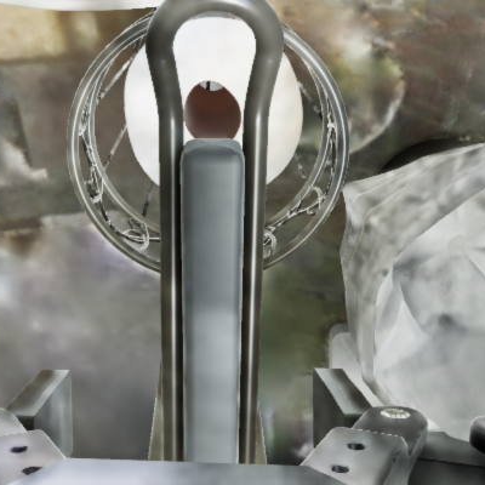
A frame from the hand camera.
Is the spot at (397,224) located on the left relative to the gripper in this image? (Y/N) N.
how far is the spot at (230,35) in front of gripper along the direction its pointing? 29.7 cm.
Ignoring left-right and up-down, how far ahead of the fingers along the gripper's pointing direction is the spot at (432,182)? 35.1 cm.
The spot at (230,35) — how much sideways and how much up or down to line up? Right by 2.4 cm; up by 16.2 cm.
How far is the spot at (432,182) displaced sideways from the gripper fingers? Right by 18.4 cm.
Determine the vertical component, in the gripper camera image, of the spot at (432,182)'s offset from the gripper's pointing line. Up by 6.3 cm.
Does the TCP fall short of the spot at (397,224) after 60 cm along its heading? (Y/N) N.
